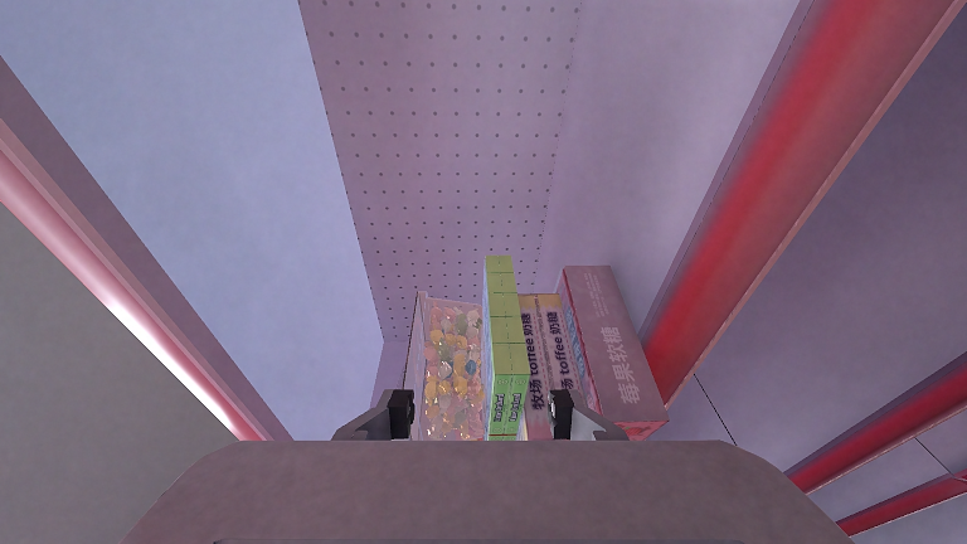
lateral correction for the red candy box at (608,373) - right
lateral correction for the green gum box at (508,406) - right
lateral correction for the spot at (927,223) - right
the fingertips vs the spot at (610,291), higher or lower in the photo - lower
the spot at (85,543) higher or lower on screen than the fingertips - lower
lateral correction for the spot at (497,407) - right
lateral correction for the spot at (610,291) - right
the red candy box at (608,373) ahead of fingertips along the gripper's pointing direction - 3 cm
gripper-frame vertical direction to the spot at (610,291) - up
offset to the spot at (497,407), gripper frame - right by 1 cm, then down by 2 cm, then forward by 2 cm
